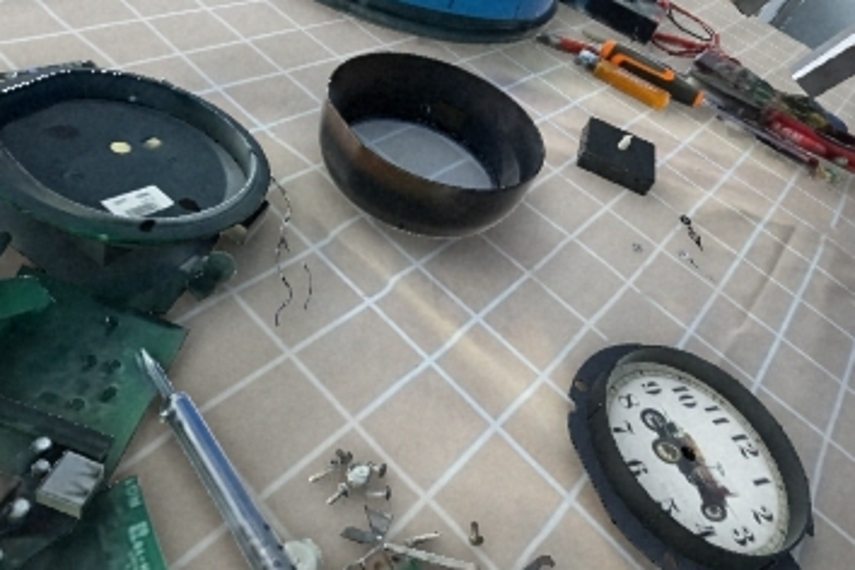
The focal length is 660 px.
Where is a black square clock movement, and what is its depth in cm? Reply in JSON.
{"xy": [631, 160], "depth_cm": 48.2}
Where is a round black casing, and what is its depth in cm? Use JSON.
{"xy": [397, 155], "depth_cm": 41.7}
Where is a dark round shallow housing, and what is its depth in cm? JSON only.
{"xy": [78, 134], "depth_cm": 31.4}
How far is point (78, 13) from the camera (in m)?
0.431
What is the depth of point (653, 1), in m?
0.738
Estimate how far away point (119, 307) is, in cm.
27.6
